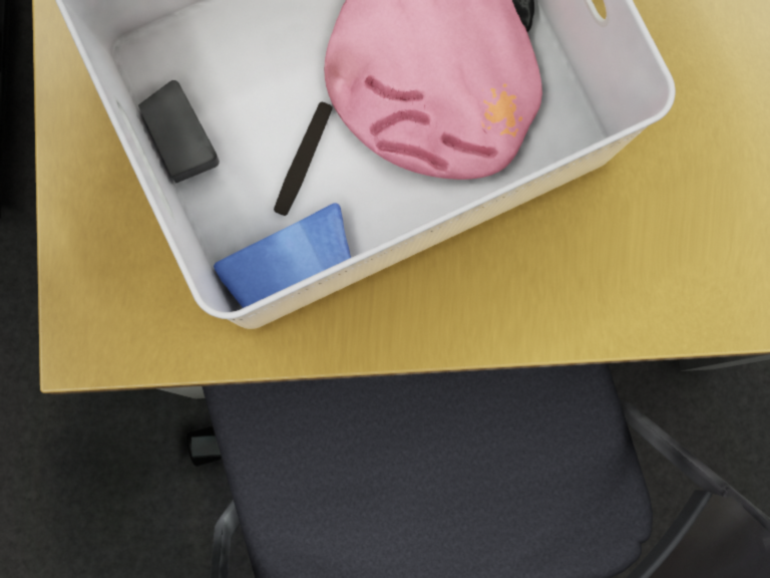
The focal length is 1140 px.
the dark gray eraser located at 166,127 width (cm) = 4.0
the dark gray eraser located at 166,127 overall length (cm) = 7.5
distance camera to the dark gray eraser located at 166,127 (cm) = 93.5
